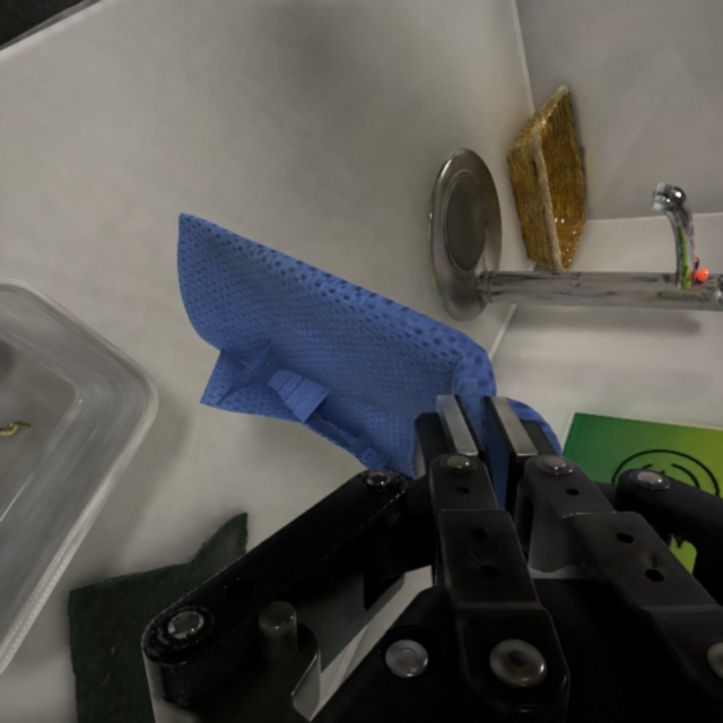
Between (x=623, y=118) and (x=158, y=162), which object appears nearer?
(x=158, y=162)

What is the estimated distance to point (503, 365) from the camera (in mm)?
811

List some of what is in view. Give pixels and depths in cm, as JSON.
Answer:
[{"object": "wicker basket", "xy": [545, 214], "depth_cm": 82.9}, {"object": "round metallic plate", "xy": [459, 207], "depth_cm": 69.4}]

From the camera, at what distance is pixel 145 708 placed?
1.218 ft

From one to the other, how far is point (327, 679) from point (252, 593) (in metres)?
0.550

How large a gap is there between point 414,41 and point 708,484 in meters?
0.558

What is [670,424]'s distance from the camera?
0.645 m

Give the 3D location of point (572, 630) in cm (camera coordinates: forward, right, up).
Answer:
(8.0, 3.0, -3.8)

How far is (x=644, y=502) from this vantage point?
0.110 m

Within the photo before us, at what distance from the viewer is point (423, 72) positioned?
0.616 metres

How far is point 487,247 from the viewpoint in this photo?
0.791m

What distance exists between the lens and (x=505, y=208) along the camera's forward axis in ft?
2.751

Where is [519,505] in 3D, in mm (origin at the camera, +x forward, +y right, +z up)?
(123, 35, -32)

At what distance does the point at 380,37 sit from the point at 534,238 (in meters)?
0.437

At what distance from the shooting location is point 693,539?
10.4 cm

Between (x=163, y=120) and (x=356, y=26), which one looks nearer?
(x=163, y=120)

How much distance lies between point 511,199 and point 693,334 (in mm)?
320

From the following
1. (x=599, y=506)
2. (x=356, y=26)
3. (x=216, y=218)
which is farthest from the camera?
(x=356, y=26)
